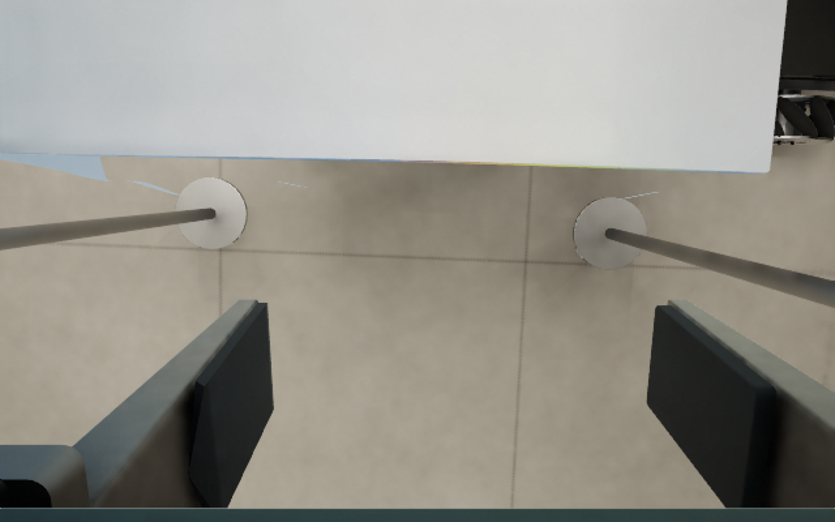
Q1. L/R offset to the spot at (x=324, y=133) from the tips? Tell me briefly.
A1. Looks like 8.1 centimeters to the left.

Q2. How much space is there between your fingertips and the spot at (x=611, y=88)? Tell me briefly.
A2. 39.6 centimeters, roughly.

Q3. Question for the scene: gripper goes 59 centimeters ahead in its facing direction — is the spot at (x=324, y=133) still beyond it?
A3. No.

Q4. In the tool frame, what's the up-or-down component of the offset to the spot at (x=324, y=133) from the tool axis? Tell me briefly.
A4. 3.0 centimeters up relative to the gripper axis.

Q5. remaining fingertip advance to the spot at (x=444, y=63)? Tell me briefly.
A5. I'd say 37.2 centimeters.

